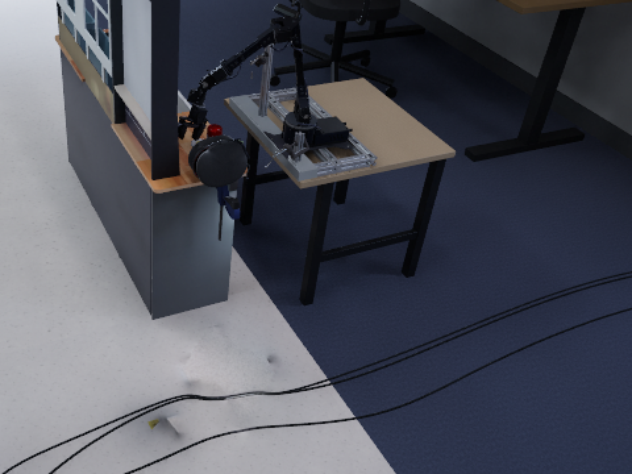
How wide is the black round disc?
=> approximately 0.6 feet
